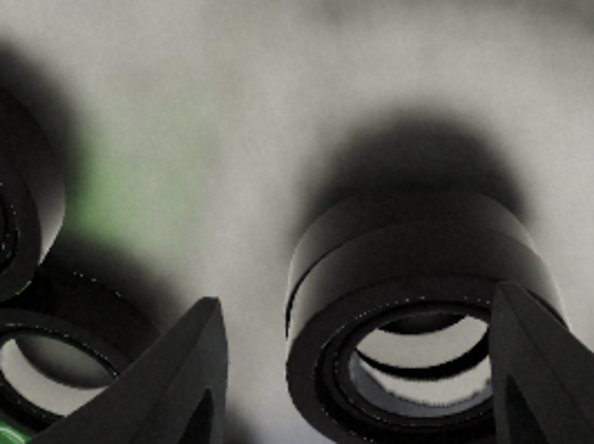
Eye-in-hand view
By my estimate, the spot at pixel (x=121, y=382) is nine centimetres from the camera.
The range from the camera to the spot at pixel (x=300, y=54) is seventeen centimetres.
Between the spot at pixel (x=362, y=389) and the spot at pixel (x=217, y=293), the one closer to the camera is the spot at pixel (x=362, y=389).
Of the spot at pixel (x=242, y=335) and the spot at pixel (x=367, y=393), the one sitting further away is the spot at pixel (x=242, y=335).
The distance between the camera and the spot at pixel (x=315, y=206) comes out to twenty centimetres.
